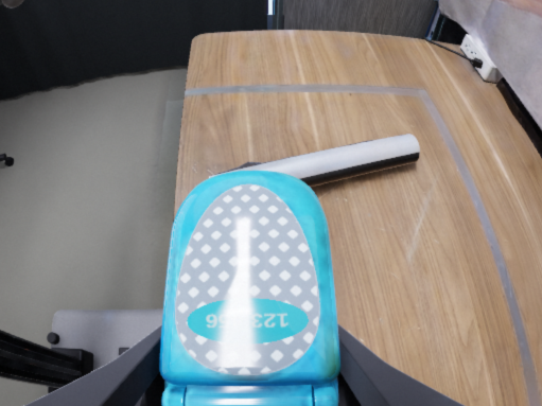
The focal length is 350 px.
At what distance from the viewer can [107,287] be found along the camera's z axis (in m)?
1.268

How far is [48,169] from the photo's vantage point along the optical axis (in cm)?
158.9

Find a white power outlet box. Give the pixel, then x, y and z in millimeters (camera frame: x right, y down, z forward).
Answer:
(487,67), at (497, -320, 651)

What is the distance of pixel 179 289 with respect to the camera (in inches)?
3.72

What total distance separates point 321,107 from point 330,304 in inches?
20.94

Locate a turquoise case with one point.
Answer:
(228,359)

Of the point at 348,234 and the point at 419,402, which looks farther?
the point at 348,234

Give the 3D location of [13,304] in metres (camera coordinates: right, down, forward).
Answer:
(-1.147, 0.436, 1.191)

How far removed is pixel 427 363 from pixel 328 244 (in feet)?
1.171

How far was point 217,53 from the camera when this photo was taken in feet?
2.194

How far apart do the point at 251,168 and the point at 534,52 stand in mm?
605

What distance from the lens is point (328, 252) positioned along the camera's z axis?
0.341ft

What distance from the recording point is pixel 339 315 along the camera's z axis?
1.292 ft

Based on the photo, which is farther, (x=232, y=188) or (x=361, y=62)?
(x=361, y=62)

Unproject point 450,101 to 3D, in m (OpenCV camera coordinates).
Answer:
(0.363, -0.211, 0.620)

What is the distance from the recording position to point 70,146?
1.671m

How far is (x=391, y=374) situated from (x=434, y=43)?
87.3 cm

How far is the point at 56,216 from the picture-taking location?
1.436 metres
